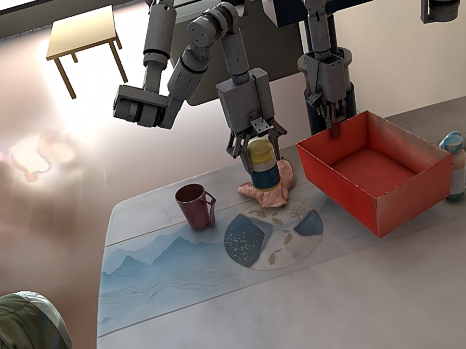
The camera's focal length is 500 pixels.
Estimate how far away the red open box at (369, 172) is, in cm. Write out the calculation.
True size ≈ 23.2 cm
Edges: (341, 207), (405, 129)
Apparent size = √((405 - 341)² + (207 - 129)²) = 101 px
Depth = focal length × true size / apparent size = 500 × 23.2 / 101 = 114.9 cm
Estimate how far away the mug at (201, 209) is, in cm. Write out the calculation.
True size ≈ 12.5 cm
Edges: (187, 184), (211, 227)
Apparent size = √((211 - 187)² + (227 - 184)²) = 49 px
Depth = focal length × true size / apparent size = 500 × 12.5 / 49 = 127.6 cm
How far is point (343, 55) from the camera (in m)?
1.476
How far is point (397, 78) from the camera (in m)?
2.232
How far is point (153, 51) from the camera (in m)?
1.095
